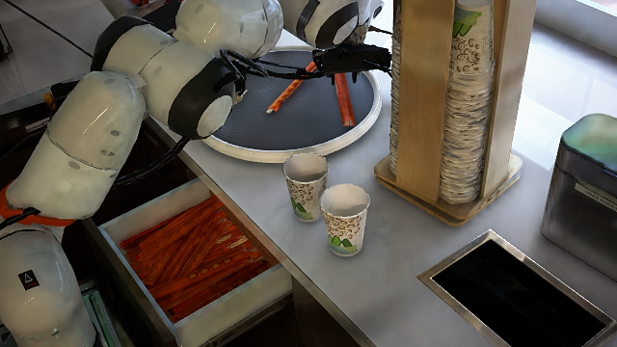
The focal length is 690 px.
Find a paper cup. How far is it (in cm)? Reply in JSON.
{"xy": [311, 167], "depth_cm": 133.9}
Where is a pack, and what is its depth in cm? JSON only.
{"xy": [173, 261], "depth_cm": 145.4}
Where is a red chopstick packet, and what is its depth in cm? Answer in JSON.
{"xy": [342, 88], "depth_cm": 164.0}
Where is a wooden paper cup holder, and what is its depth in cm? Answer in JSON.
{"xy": [416, 62], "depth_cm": 116.1}
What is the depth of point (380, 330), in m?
1.142
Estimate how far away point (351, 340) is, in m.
1.201
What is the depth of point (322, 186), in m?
1.288
